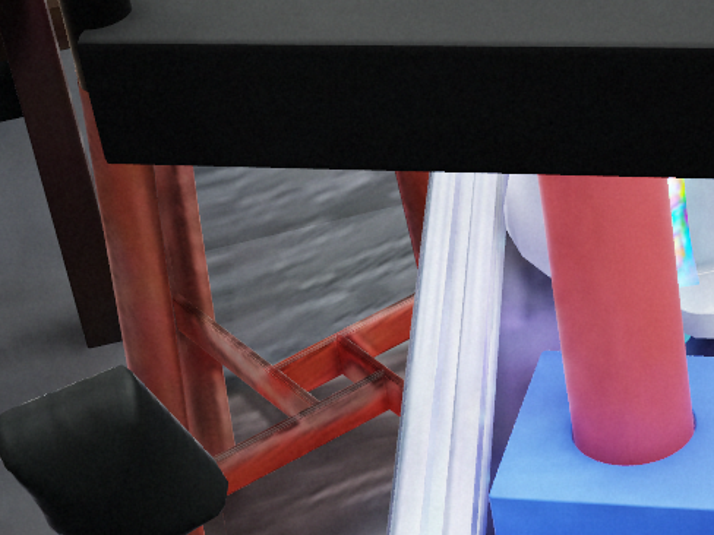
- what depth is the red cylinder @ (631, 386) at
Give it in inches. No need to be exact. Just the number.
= 28
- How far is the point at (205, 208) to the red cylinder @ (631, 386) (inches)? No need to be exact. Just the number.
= 79
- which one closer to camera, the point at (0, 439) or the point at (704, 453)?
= point at (0, 439)
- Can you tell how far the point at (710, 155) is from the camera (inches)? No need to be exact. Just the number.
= 15
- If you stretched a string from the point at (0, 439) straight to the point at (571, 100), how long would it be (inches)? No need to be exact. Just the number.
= 5
